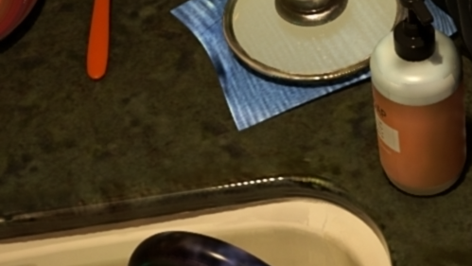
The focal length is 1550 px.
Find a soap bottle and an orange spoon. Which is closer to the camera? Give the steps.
Soap bottle: at (398, 85), depth ≈ 107.8 cm
Orange spoon: at (97, 62), depth ≈ 127.2 cm
Depths: 107.8 < 127.2
Answer: soap bottle
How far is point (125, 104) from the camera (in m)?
1.246
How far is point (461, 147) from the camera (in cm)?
114.1
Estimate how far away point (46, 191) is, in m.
1.185
